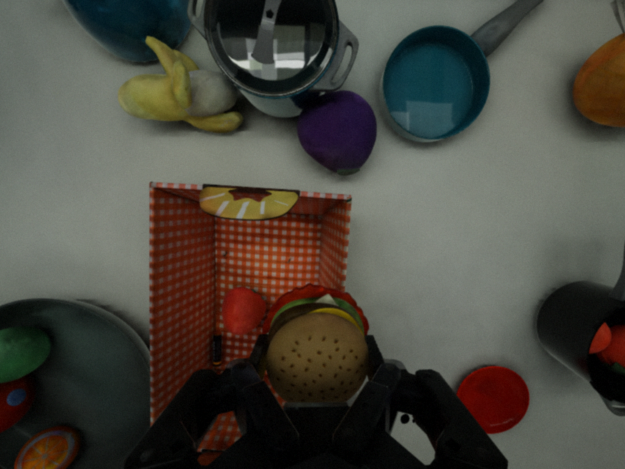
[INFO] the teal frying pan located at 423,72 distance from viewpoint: 322 millimetres
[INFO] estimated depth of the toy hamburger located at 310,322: 176 millimetres
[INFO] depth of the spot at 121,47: 300 millimetres
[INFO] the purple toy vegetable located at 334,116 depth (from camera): 271 millimetres
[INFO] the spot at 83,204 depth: 354 millimetres
